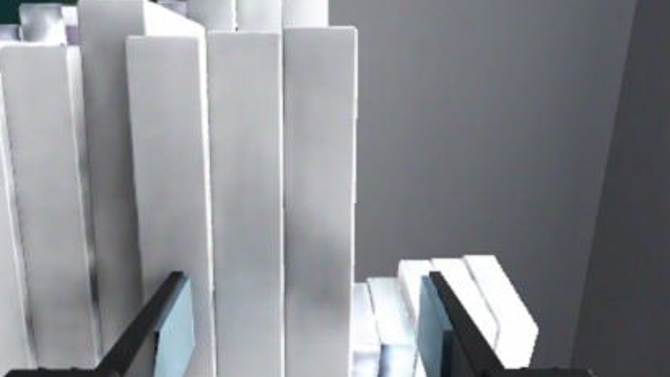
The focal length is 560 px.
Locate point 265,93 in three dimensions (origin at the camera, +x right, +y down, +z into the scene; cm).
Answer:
(-2.3, -3.2, 19.0)

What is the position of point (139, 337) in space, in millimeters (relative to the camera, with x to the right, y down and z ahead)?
(-55, 41, 155)

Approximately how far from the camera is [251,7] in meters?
0.312

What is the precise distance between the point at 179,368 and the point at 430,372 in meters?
0.082

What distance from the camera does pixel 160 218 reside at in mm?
194

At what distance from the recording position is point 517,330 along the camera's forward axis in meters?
0.377

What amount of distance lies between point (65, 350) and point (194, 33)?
0.521ft

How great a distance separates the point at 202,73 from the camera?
0.184 meters

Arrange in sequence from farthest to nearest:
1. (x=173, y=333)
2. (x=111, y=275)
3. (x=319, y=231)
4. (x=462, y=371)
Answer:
(x=111, y=275), (x=319, y=231), (x=173, y=333), (x=462, y=371)

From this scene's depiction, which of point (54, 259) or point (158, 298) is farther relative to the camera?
point (54, 259)

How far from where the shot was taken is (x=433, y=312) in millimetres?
177

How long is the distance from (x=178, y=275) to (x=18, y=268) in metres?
0.069

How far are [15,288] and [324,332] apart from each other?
4.73 inches

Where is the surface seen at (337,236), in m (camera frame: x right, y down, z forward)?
(0.001, 0.017, 0.202)

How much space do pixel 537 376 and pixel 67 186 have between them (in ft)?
0.561

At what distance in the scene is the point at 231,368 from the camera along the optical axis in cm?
20.9

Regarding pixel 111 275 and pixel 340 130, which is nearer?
pixel 340 130

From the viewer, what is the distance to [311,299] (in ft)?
0.677

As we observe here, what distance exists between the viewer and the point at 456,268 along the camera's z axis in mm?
457

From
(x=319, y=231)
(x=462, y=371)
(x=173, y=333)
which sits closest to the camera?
(x=462, y=371)

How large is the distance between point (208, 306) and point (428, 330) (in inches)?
3.08

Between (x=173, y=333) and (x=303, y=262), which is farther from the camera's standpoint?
(x=303, y=262)

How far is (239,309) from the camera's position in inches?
8.07
